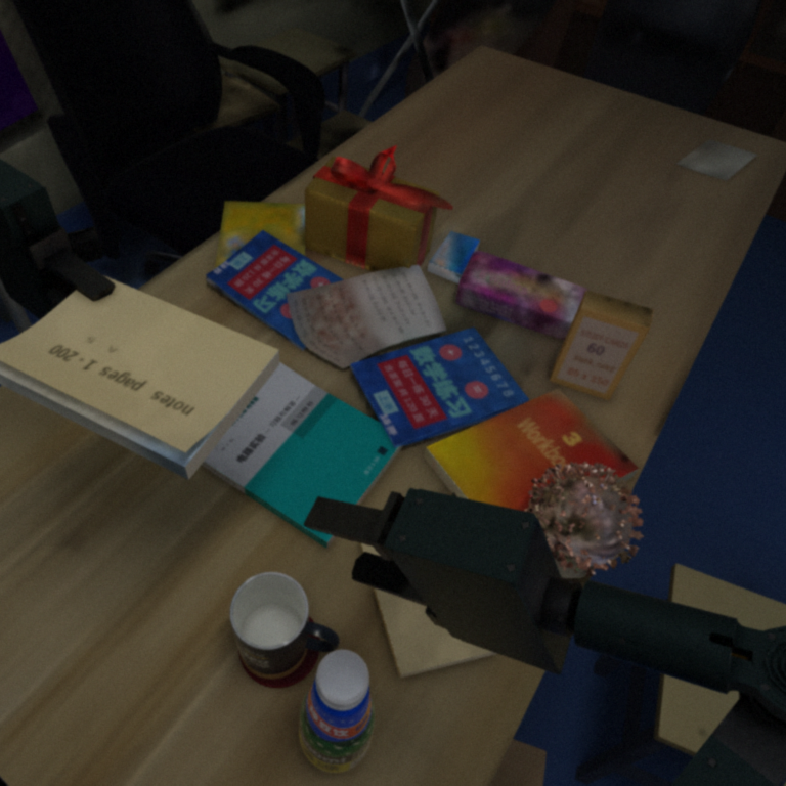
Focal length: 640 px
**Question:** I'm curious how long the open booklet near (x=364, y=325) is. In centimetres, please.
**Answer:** 23.0

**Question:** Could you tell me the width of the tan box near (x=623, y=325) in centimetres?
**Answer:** 9.3

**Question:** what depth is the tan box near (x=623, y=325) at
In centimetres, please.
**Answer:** 84.5

